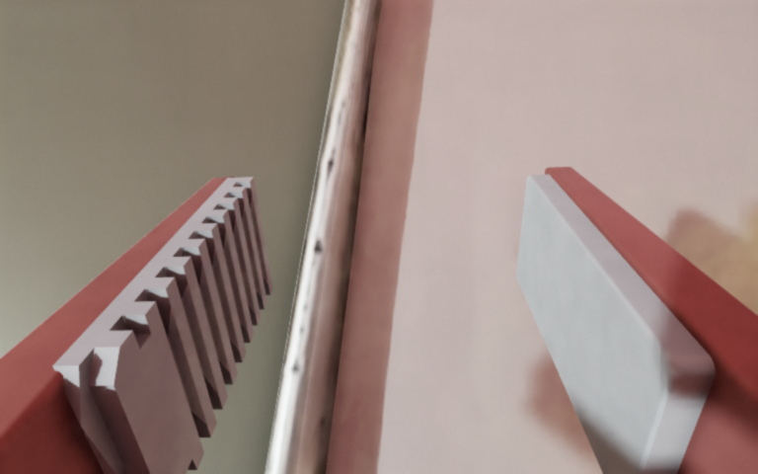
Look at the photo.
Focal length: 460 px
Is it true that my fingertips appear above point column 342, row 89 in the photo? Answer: No.
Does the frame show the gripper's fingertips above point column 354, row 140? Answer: No.
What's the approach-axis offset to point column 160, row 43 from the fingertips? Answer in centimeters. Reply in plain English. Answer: Moving straight along its axis, the tool tip reaches the level of point column 160, row 43 after 13.4cm.
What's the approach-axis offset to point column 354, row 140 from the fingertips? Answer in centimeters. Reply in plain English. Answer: Moving straight along its axis, the tool tip reaches the level of point column 354, row 140 after 10.5cm.
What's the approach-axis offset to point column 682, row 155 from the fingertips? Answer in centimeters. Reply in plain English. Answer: Moving straight along its axis, the tool tip reaches the level of point column 682, row 155 after 13.5cm.
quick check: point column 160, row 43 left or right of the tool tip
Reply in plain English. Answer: From the hand's current position, point column 160, row 43 is to the left.
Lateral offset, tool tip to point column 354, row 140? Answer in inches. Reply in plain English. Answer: The sideways correction needed to align the end effector with point column 354, row 140 is 0.6in left.
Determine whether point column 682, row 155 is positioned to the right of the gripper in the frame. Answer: Yes
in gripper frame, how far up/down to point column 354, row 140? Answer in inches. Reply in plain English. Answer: In the gripper's own frame, the vertical correction needed to align with point column 354, row 140 is 0.6in down.
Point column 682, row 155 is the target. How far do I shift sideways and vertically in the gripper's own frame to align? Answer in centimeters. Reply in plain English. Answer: The alignment correction needed for point column 682, row 155 in the gripper's frame is 12.8cm right and 2.8cm down.
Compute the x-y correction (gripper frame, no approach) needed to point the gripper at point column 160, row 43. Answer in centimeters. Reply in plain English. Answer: The in-plane displacement from the gripper axis to point column 160, row 43 amounts to 9.5cm left and 1.7cm up.
